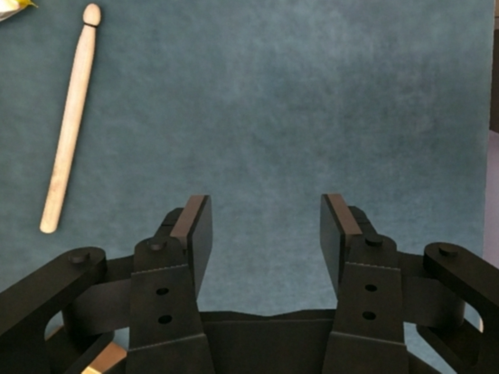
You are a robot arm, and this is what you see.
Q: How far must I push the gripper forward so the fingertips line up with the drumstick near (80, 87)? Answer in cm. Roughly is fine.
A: 26 cm.
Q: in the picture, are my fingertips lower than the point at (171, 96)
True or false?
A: True.
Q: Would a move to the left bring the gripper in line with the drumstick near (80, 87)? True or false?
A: True.
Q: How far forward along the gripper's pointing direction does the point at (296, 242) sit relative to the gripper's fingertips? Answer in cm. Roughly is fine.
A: 27 cm.
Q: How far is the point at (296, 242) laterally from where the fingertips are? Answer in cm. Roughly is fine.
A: Right 3 cm.
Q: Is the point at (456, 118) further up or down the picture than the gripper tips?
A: Up.
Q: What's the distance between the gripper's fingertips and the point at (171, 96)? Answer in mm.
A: 287 mm.
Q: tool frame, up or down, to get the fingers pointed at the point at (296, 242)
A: Down.
